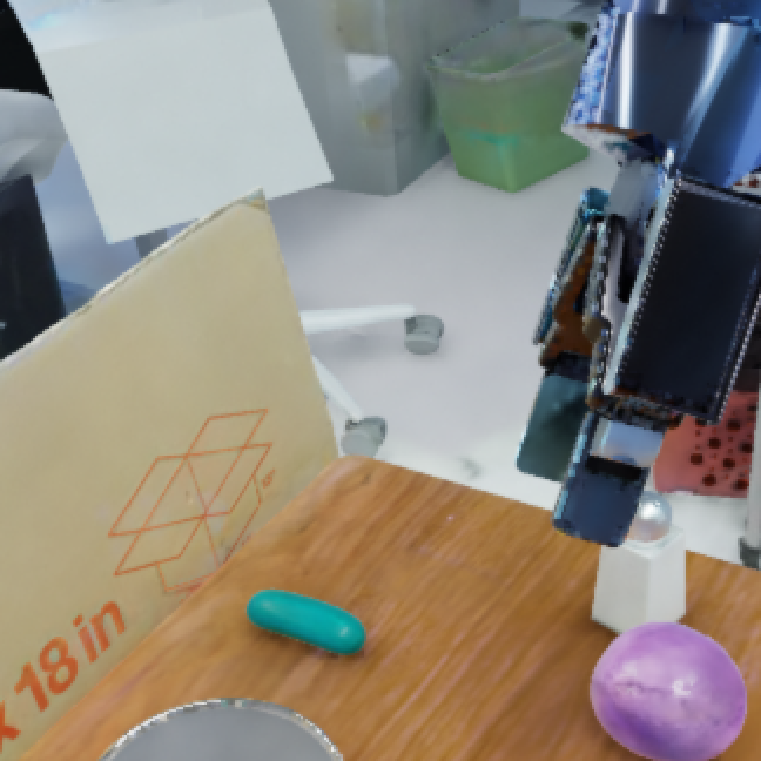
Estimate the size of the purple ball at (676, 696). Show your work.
Physical size ≈ 6.6 cm
Endpoints: (599, 661), (741, 726)
Apparent size = √((741 - 599)² + (726 - 661)²) = 156 px
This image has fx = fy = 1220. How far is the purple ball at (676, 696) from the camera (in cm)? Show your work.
Distance from the camera = focal length × physical size / apparent size = 1220 × 6.6 / 156 = 51.6 cm
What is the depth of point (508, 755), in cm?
57.9
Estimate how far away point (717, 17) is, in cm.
33.6
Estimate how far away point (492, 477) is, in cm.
201.9
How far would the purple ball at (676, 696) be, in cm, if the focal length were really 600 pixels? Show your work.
Distance from the camera = focal length × physical size / apparent size = 600 × 6.6 / 156 = 25.4 cm
